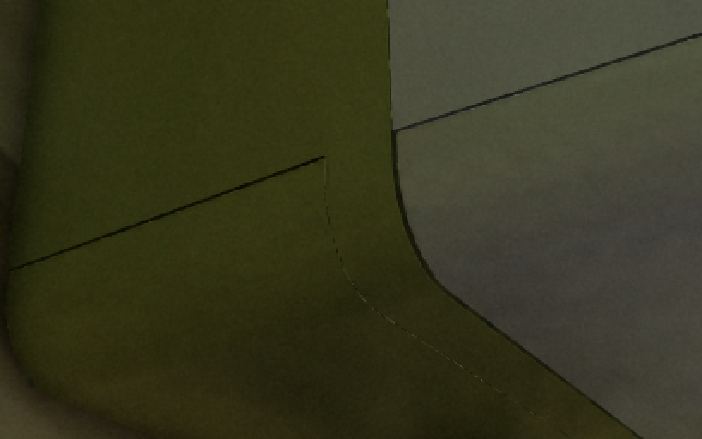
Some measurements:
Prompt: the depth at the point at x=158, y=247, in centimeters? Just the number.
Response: 16

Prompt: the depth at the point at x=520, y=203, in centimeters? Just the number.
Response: 14

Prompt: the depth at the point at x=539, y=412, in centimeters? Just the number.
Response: 20

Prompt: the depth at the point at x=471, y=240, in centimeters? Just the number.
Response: 14

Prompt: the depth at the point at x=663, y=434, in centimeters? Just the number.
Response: 21

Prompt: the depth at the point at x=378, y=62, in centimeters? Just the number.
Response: 15

